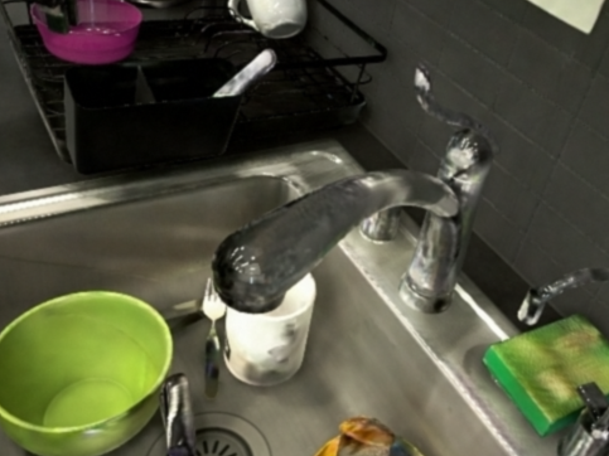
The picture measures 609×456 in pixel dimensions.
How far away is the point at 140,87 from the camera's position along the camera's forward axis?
60.2cm

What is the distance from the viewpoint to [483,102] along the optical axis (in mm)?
639

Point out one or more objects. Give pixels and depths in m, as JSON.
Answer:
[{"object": "green bowl", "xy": [42, 393], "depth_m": 0.629}, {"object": "cutlery caddy", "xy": [169, 106], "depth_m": 0.579}, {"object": "faucet", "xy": [457, 190], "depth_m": 0.509}]

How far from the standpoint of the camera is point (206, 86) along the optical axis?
651 millimetres

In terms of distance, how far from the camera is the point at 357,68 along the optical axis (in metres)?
0.835

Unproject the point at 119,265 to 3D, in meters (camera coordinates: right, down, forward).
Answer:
(-0.195, 0.037, 0.716)

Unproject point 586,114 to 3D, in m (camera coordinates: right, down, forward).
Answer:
(0.258, -0.104, 0.526)

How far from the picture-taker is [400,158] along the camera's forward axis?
0.796 meters

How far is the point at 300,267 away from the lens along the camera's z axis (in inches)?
13.51

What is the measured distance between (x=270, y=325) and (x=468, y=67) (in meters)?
0.341

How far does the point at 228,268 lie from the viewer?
331 millimetres

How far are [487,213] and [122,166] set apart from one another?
1.261 feet

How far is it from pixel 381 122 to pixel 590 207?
1.105ft

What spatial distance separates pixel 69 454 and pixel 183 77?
346 mm

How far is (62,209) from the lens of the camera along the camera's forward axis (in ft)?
2.123
